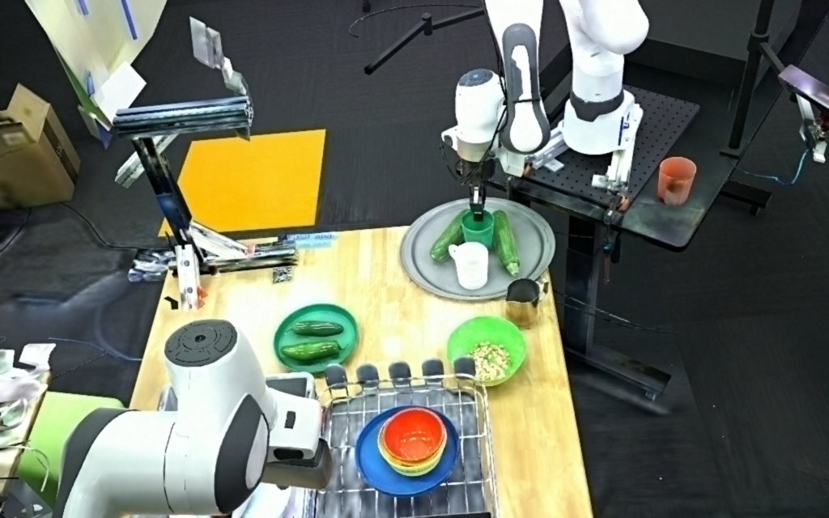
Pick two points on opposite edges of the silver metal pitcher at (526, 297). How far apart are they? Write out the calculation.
Actual size: about 10.4 cm
Endpoints: (526, 278), (526, 327)
Size in pixels = 327 - 278 = 49 px
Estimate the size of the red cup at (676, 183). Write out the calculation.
Actual size: about 11.3 cm
Endpoints: (675, 206), (678, 157)
Size in pixels = sqrt((678 - 675)^2 + (206 - 157)^2) = 49 px
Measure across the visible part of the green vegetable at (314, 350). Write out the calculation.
Actual size: about 13.1 cm
Endpoints: (283, 354), (345, 348)
Size in pixels = sqrt((345 - 283)^2 + (354 - 348)^2) = 62 px
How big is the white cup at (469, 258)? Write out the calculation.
Actual size: about 10.5 cm
Endpoints: (467, 242), (474, 289)
Size in pixels = sqrt((474 - 467)^2 + (289 - 242)^2) = 48 px
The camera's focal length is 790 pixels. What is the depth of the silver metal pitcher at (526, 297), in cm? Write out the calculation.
Distance from the camera = focal length * actual size / size in pixels = 790 * 10.4 / 49 = 167.7 cm
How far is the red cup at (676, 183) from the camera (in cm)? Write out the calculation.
Distance from the camera = focal length * actual size / size in pixels = 790 * 11.3 / 49 = 182.2 cm
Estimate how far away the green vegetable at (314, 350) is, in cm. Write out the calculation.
Distance from the camera = focal length * actual size / size in pixels = 790 * 13.1 / 62 = 166.9 cm
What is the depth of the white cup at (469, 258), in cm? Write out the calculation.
Distance from the camera = focal length * actual size / size in pixels = 790 * 10.5 / 48 = 172.8 cm
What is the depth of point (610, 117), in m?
1.803
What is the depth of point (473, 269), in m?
1.695
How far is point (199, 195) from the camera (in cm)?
326.2
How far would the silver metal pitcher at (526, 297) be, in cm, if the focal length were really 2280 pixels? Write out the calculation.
Distance from the camera = focal length * actual size / size in pixels = 2280 * 10.4 / 49 = 483.9 cm
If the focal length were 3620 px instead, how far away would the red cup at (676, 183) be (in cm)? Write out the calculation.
Distance from the camera = focal length * actual size / size in pixels = 3620 * 11.3 / 49 = 834.8 cm
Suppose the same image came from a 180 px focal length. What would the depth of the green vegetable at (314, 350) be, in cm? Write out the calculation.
Distance from the camera = focal length * actual size / size in pixels = 180 * 13.1 / 62 = 38.0 cm
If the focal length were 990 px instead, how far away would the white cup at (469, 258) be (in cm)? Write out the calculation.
Distance from the camera = focal length * actual size / size in pixels = 990 * 10.5 / 48 = 216.6 cm
